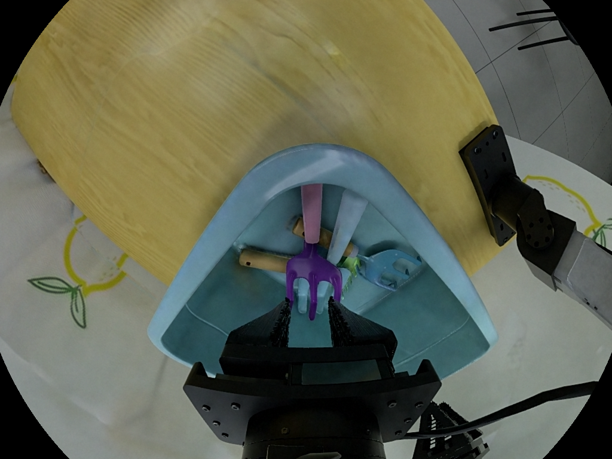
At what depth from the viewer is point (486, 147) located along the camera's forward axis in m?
0.20

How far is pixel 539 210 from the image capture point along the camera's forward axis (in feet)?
0.49

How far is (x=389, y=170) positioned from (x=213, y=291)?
0.830ft

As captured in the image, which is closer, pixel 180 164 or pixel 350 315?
pixel 350 315

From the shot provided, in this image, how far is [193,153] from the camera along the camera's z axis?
0.24m

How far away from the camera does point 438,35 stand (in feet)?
0.53

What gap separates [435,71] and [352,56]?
100 millimetres

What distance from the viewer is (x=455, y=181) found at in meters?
0.26

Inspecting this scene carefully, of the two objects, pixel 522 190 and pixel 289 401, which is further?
pixel 522 190

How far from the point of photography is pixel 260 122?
0.23 meters

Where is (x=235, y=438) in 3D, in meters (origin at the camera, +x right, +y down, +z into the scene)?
(-0.037, 0.109, 0.078)

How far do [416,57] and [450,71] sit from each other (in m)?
0.05

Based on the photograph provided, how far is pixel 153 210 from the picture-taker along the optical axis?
278 mm

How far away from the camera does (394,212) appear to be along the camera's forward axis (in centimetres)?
8.7

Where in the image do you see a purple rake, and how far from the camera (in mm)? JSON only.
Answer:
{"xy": [310, 270], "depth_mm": 280}

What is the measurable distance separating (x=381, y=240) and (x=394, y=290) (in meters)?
0.09

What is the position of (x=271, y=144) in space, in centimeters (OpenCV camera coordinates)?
(-3.8, -9.5, 23.9)

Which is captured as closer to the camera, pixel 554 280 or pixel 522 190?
pixel 554 280
